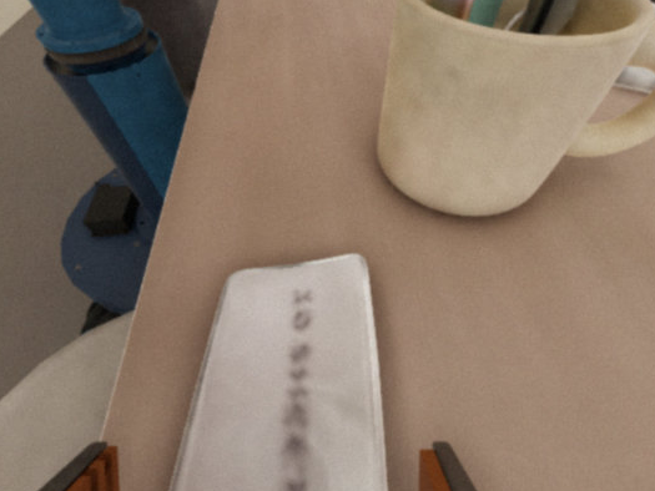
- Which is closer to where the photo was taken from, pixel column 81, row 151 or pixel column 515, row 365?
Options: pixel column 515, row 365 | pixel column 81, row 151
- pixel column 515, row 365
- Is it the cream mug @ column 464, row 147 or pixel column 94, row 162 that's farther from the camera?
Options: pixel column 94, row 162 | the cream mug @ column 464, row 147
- pixel column 94, row 162
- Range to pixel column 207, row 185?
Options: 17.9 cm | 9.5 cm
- 17.9 cm
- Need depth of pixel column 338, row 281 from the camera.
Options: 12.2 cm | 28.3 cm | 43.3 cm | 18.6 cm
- 12.2 cm
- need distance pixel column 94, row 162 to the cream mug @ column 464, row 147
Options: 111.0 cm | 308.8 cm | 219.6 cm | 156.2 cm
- 156.2 cm
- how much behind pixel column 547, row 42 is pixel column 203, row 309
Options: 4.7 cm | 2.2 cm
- 4.7 cm
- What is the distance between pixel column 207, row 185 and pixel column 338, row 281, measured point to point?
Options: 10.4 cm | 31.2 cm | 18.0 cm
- 10.4 cm
